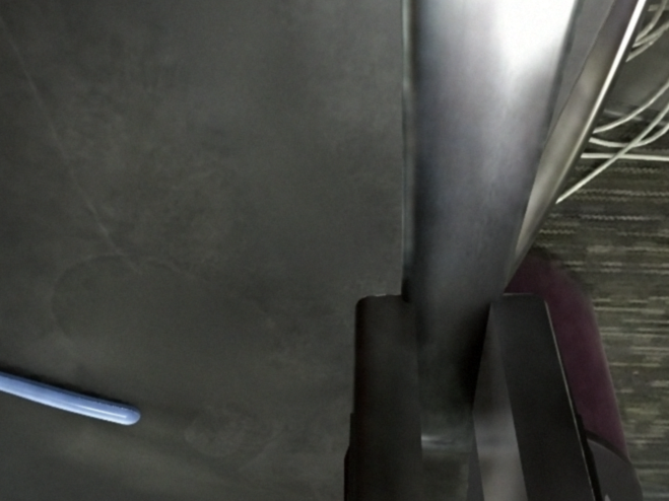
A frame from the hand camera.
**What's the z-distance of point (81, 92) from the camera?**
About 0.383 meters

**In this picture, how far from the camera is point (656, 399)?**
About 1.860 meters

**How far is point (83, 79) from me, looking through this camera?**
About 0.379 meters

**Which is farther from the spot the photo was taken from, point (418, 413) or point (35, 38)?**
Point (35, 38)

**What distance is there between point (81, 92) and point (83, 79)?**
About 0.007 meters

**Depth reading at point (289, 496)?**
About 0.597 meters

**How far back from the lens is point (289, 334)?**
About 0.485 meters

